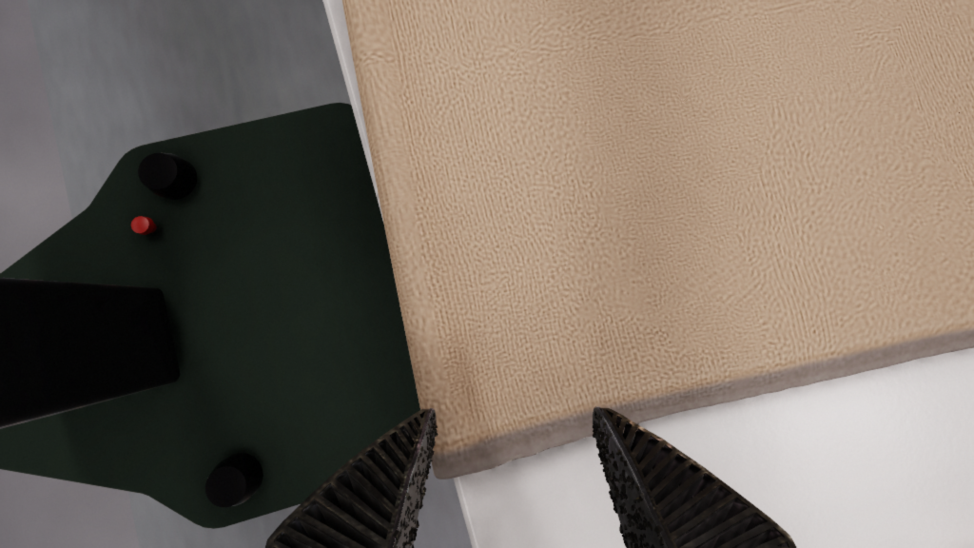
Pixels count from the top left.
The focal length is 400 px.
Prompt: How far must you still advance to be level with the spot at pixel <570, 127>? (Unit: inches) A rough figure will do.
Response: 4

Prompt: The spot at pixel <921, 265> is the target. How far do I shift sideways and vertically to align? (Unit: inches) A rough figure will do. Positive means left and down.
Response: [-7, -1]

Prompt: The gripper needs to line up with the spot at pixel <847, 365>; what side-to-side move does that take? (Unit: inches) A rough figure will do. Use signs: + is left.
Response: -6

